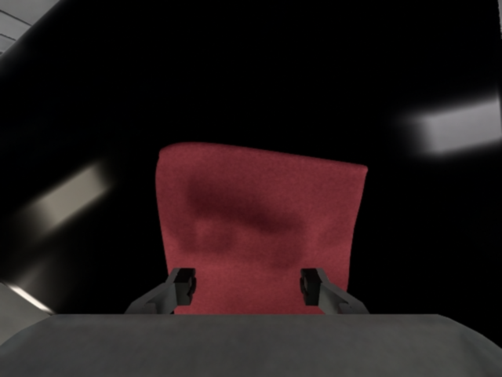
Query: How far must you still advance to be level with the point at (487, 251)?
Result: 3.3 cm.
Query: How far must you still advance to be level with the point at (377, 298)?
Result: 4.4 cm.
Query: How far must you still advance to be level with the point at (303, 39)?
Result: 1.9 cm.
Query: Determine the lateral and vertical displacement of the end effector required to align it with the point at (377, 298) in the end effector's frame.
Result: Right by 13.1 cm, then down by 6.2 cm.
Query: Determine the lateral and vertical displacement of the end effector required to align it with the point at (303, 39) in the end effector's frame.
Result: Right by 3.5 cm, then up by 15.4 cm.
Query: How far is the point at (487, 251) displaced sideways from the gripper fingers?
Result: Right by 21.2 cm.
